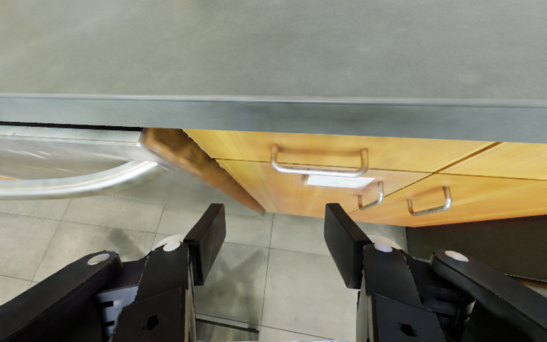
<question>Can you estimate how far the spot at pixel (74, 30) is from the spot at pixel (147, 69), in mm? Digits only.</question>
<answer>95</answer>
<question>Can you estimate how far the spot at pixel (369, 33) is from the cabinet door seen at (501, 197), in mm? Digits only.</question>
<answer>372</answer>
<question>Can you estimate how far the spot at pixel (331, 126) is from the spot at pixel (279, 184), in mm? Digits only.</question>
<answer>256</answer>
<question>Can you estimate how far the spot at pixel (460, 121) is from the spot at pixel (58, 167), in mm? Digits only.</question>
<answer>469</answer>
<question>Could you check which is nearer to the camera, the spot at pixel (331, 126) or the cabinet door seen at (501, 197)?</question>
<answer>spot at pixel (331, 126)</answer>
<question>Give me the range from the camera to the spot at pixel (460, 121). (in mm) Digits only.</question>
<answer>104</answer>
